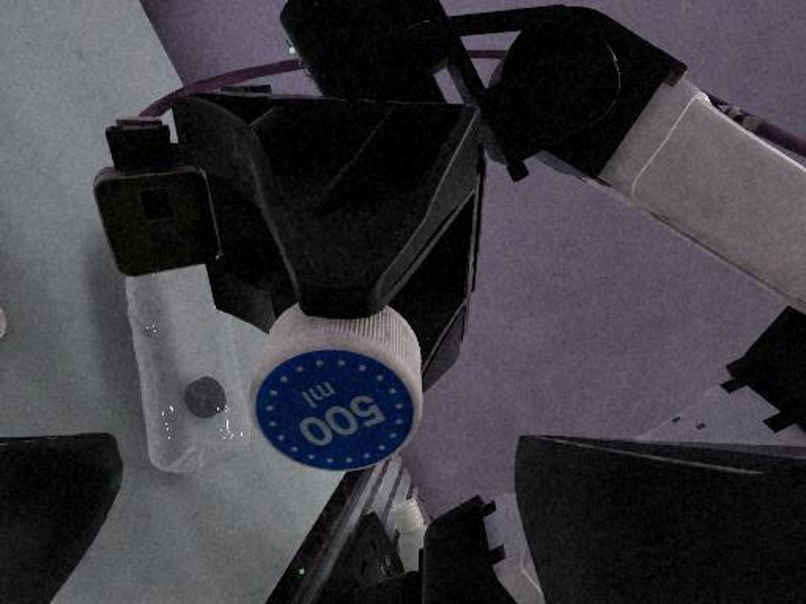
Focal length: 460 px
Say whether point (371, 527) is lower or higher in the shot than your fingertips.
Lower.
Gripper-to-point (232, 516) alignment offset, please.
0.104 m left, 0.225 m down.
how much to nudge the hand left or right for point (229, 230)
0.051 m left.
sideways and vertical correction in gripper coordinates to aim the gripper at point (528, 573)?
0.096 m right, 0.227 m down.
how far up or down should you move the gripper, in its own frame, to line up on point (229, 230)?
0.002 m up.
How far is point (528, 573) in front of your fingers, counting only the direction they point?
Approx. 0.118 m.
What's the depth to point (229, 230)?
Approx. 0.181 m.
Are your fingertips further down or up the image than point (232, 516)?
Up.
